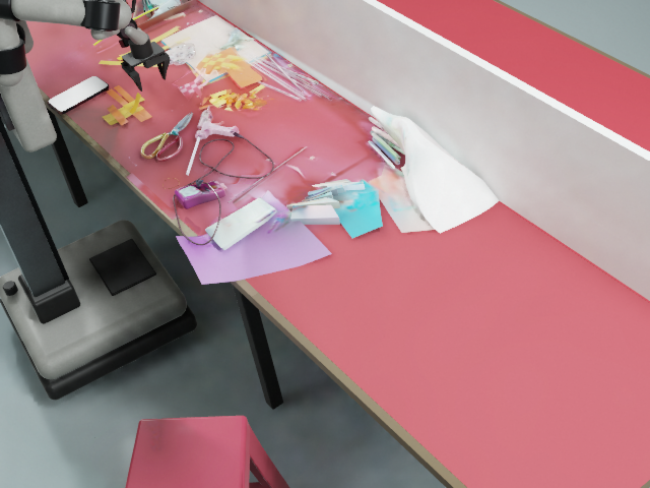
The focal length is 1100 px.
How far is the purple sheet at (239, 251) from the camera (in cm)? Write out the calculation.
Actual span ≈ 27.5 cm
Edges: (196, 273), (300, 221)
Apparent span = √((300 - 196)² + (273 - 221)²) = 116 px
Depth = focal length × actual span / apparent span = 1100 × 27.5 / 116 = 260.8 cm
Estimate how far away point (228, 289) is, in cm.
354.4
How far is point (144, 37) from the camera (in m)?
2.885
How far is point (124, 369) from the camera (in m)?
3.355
